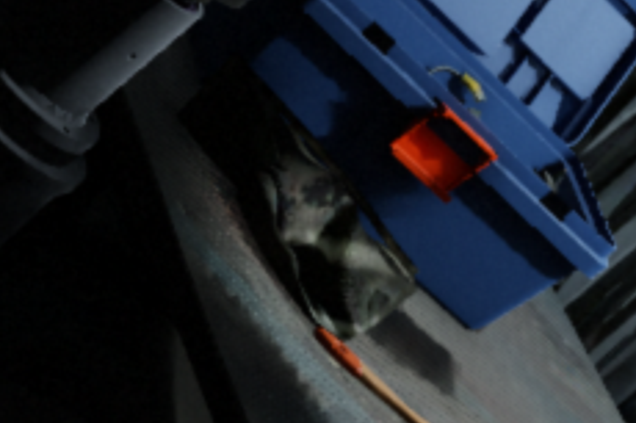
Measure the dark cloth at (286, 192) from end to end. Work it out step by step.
Actual size ≈ 20.3 cm
Edge pixels: (204, 83), (381, 319)
Apparent size = sqrt((381 - 204)^2 + (319 - 83)^2) = 295 px
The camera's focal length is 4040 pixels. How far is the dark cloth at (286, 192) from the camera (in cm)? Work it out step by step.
Depth = focal length * actual size / apparent size = 4040 * 20.3 / 295 = 278.0 cm
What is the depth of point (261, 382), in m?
2.52
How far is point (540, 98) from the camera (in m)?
3.16
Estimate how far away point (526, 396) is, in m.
3.05
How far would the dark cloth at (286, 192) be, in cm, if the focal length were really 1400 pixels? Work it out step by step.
Depth = focal length * actual size / apparent size = 1400 * 20.3 / 295 = 96.3 cm
